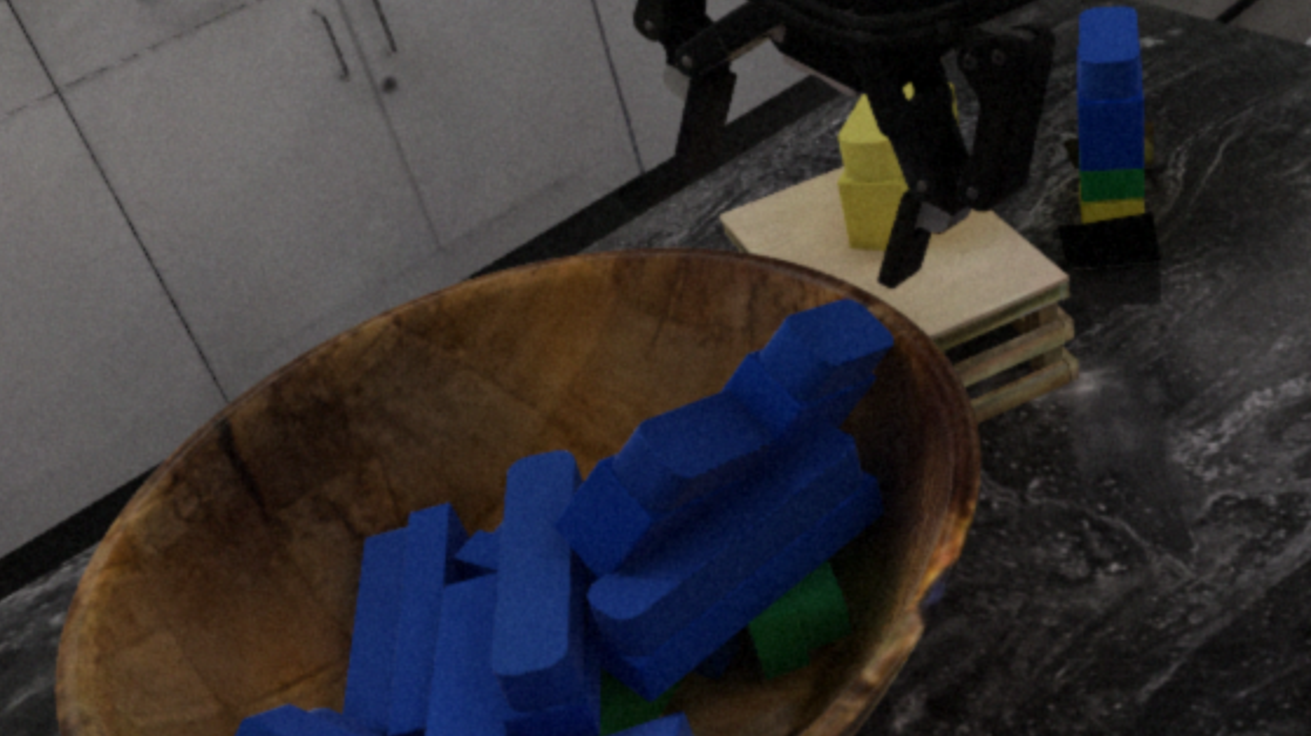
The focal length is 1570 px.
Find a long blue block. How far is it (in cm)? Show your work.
Position in the image: (725, 537)
Opposite edges: (600, 660), (858, 454)
Size in the image = sqrt((858 - 600)**2 + (660 - 454)**2) = 330 px
True size ~ 12.7 cm
Depth = focal length * true size / size in the image = 1570 * 12.7 / 330 = 60.4 cm
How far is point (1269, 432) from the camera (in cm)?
70.2
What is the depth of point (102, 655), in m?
0.580
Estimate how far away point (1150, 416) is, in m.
0.723
